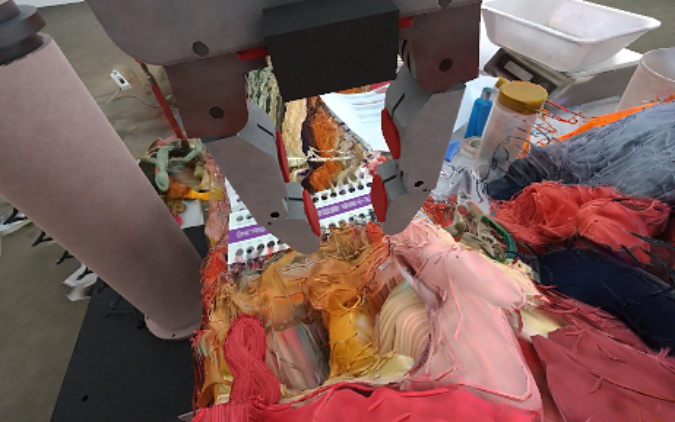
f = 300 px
[request] Along the viewing direction, how far away is the coral yarn hank at x=544, y=231?
[reply] 36.1 centimetres.
[request] Along the viewing direction, how far away is the spot at x=215, y=262?
[reply] 40.3 centimetres.
[request] Along the viewing direction, how far away is the brownish-orange threads at x=218, y=284?
[reply] 37.2 centimetres.
[request] Along the viewing direction, how far away is the spot at x=108, y=333?
[reply] 72.0 centimetres.
[request] Along the viewing direction, how far away is the spot at x=214, y=215?
[reply] 47.2 centimetres.
[request] Along the viewing direction, how far away is the white plastic tray at x=544, y=43?
[reply] 54.7 centimetres.
[request] Who's farther from the camera here, the spot at x=91, y=276 or the spot at x=6, y=400?
[reply] The spot at x=91, y=276.
[request] How far is the spot at x=551, y=336 from me, looking through this camera?
[reply] 19.6 centimetres.
